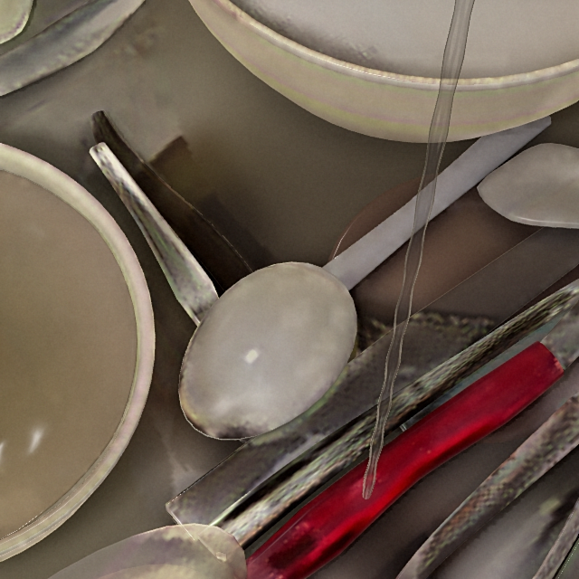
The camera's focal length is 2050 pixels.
Question: Can you tell how far the pale utensil near [513, 188] is from the camera in m? No need to be exact.
Answer: 0.56 m

Question: Let me know the depth of the thin metal utensil near [559, 552]. (Unit: m) No need to be exact.
Answer: 0.51 m

Question: How far apart, point to point, are the thin metal utensil near [559, 552] and the red handled utensil near [288, 549] in m? No need to be exact.
Answer: 0.07 m

Question: How far does the camera sit from the spot at [197, 461] in m? No need to be exact.
Answer: 0.53 m

Question: Depth estimate for the spot at [469, 448], please. (Unit: m) No need to be exact.
Answer: 0.54 m

Question: How far back from the lens is the red handled utensil near [288, 549] in m? No need to be exact.
Answer: 0.51 m

Question: Where along the depth axis is the spot at [409, 208], counting from the camera in m? No need to be exact.
Answer: 0.56 m

